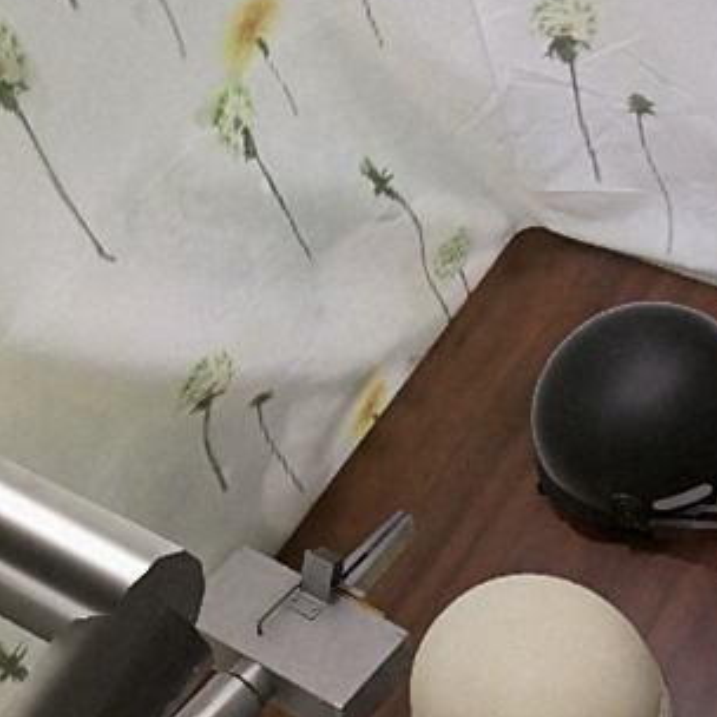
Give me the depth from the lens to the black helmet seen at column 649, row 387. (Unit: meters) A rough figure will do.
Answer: 1.8
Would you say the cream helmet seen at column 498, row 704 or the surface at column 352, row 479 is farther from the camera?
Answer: surface at column 352, row 479
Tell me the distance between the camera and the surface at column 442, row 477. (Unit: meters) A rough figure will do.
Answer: 2.0
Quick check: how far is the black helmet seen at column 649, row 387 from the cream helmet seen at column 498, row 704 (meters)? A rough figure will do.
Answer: 0.3
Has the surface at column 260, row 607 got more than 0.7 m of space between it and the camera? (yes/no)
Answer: yes
